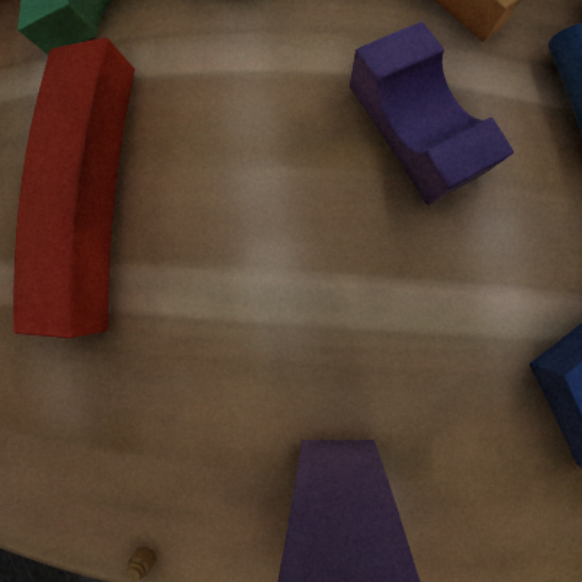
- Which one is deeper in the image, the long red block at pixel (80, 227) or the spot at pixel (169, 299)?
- The spot at pixel (169, 299).
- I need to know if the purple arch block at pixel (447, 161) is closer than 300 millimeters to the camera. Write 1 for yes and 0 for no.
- 1
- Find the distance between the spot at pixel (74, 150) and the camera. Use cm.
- Around 18.0 centimeters.
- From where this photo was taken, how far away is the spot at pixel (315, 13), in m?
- I'd estimate 0.211 meters.
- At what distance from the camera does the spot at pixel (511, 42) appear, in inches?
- The spot at pixel (511, 42) sits about 8.0 inches away.
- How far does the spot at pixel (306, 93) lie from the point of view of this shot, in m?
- Somewhere near 0.211 meters.
